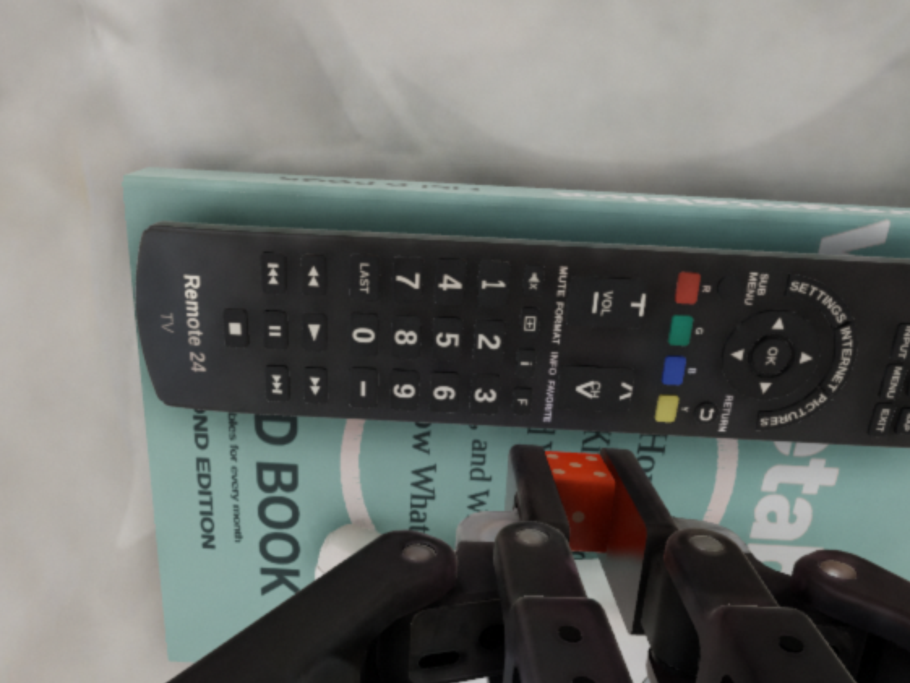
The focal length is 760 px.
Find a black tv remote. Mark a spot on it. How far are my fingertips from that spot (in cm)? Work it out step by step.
Where the fingertips would meet: at (565, 488), depth ≈ 16.8 cm
Black tv remote: at (461, 320), depth ≈ 18.8 cm
Ahead = object depth - fingertip depth = 18.8 - 16.8 = 2.0 cm
Right of the fingertips ≈ -2.2 cm
Down from the fingertips ≈ -3.8 cm
Straight-line distance = √(ahead² + right² + down²) = √(2.0² + (-2.2)² + (-3.8)²) = 4.8 cm
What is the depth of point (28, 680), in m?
0.280
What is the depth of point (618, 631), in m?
0.206
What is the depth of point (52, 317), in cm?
24.2
